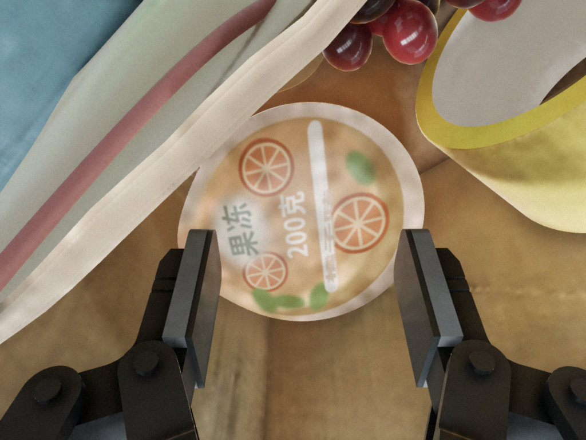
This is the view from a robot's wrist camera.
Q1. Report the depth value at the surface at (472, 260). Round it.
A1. 7 in.

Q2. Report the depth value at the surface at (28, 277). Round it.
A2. 2 in.

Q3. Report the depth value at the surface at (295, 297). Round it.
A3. 8 in.

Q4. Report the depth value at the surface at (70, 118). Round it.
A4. 5 in.

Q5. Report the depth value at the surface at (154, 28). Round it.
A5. 5 in.

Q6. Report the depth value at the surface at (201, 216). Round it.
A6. 7 in.

